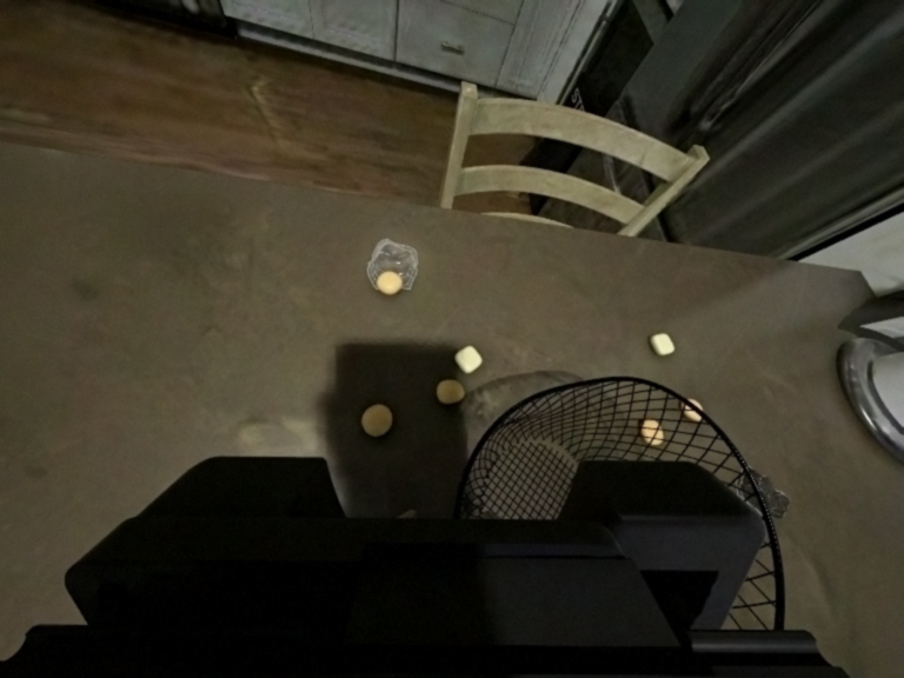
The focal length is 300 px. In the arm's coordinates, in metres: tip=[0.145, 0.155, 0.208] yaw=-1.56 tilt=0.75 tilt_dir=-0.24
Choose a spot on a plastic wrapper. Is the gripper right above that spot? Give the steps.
Plastic wrapper: pixel (394, 263)
Going straight down, the gripper lands at: (418, 495)
Gap right in the image ≈ -0.036 m
Gap up in the image ≈ 0.210 m
Image right, in the arm's axes = (cos(yaw), sin(yaw)) = (cos(-1.56), sin(-1.56)) = (0.011, -1.000)
Image up, in the arm's axes = (-sin(yaw), cos(yaw)) = (1.000, 0.011)
Move = gap right × image right + gap up × image up = -0.036 × (0.011, -1.000) + 0.210 × (1.000, 0.011) = (0.210, 0.038) m
Target = tip + move = (0.145, 0.155) + (0.210, 0.038) = (0.355, 0.193) m
Distance to move = √(0.210² + 0.038²) = 0.213 m
Lined up (within 0.02 m)? 0.213 ≥ 0.02, so no
